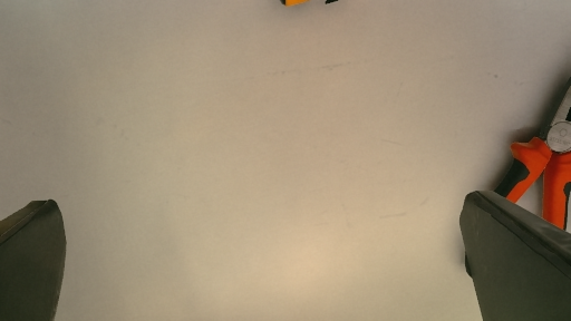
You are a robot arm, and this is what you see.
- I want to know how far the spot at pixel (476, 319) is from the camera. Reply in plain English.
- The spot at pixel (476, 319) is at a depth of 0.464 m.
- Find the depth of the spot at pixel (245, 56). Reply in plain English.
- From the viewpoint of this photo, the spot at pixel (245, 56) is 0.407 m away.
- Distance from camera to the spot at pixel (544, 25): does it exceed 0.87 m? Yes or no?
- no
